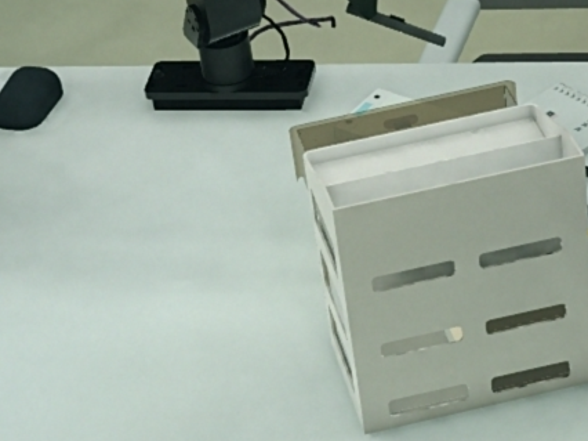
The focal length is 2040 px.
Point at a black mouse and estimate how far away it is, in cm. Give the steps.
Pixel: (11, 108)
Edges: (6, 129), (48, 68)
Apparent size = sqrt((48 - 6)**2 + (129 - 68)**2) = 74 px
True size ~ 9.4 cm
Distance from the camera = focal length * true size / apparent size = 2040 * 9.4 / 74 = 259.1 cm
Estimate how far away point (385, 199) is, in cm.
178.7
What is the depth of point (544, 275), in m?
1.86
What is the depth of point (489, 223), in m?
1.82
